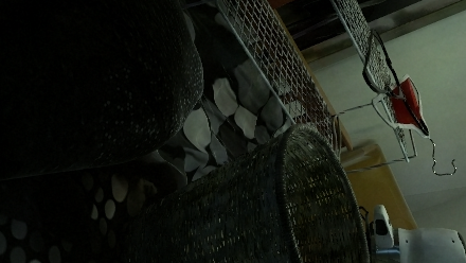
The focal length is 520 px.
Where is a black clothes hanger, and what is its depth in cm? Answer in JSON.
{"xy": [400, 94], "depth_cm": 110.5}
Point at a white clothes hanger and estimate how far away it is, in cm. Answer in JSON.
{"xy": [373, 103], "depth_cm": 96.0}
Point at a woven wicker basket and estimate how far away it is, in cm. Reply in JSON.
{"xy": [228, 183], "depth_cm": 66.0}
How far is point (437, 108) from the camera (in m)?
2.681
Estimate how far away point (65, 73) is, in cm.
54.1
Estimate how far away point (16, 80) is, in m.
0.495
